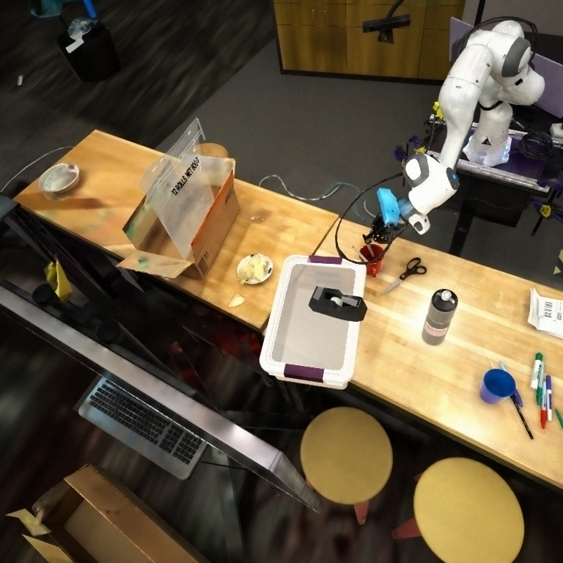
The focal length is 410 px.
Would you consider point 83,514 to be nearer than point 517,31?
No

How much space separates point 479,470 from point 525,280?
66.1cm

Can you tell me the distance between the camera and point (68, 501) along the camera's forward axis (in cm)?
204.8

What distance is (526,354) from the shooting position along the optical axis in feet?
4.127

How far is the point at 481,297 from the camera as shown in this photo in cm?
138.4

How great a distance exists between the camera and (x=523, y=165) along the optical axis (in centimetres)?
173.1

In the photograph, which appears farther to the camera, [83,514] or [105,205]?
[83,514]

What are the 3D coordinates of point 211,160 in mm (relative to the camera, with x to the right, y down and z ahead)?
(-288, -499, 1693)

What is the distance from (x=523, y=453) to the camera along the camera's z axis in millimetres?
1113

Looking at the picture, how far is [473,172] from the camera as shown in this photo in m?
1.765

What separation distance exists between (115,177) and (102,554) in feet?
6.053

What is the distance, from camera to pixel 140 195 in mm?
1937

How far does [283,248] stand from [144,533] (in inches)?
54.73

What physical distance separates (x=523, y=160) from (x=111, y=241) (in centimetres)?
179.8

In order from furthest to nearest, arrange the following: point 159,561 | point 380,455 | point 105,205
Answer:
point 105,205, point 159,561, point 380,455

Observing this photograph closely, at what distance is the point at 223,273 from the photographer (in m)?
1.608

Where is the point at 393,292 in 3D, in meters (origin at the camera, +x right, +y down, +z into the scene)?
(0.394, 0.037, 1.449)
